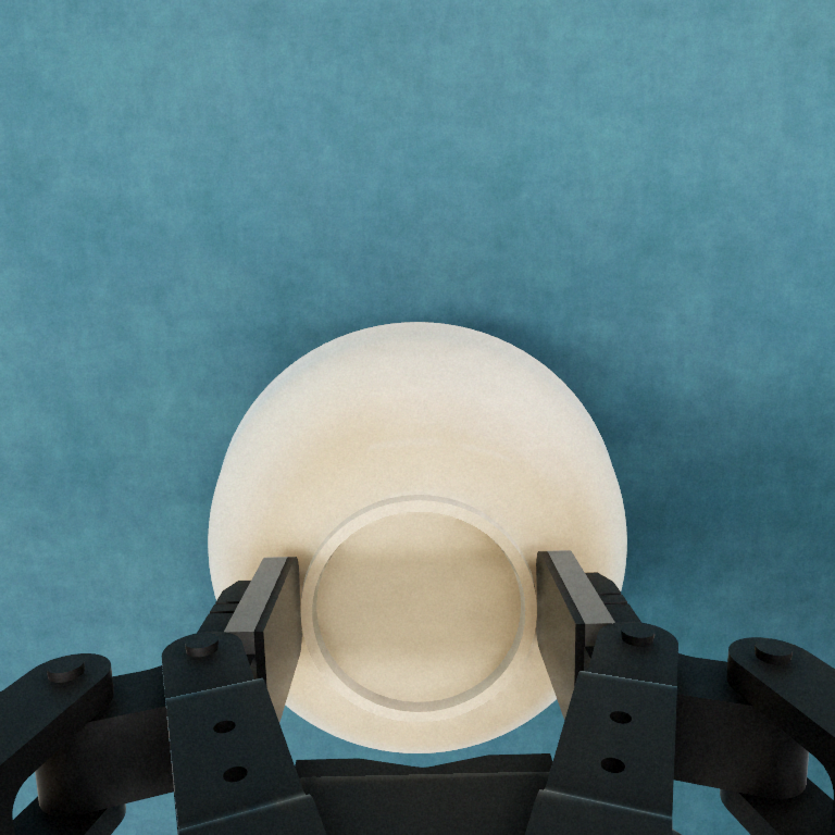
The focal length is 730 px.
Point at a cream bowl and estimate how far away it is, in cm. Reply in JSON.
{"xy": [358, 485], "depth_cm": 15.7}
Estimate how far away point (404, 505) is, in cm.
15.2
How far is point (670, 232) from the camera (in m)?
0.242
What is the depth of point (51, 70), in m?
0.230
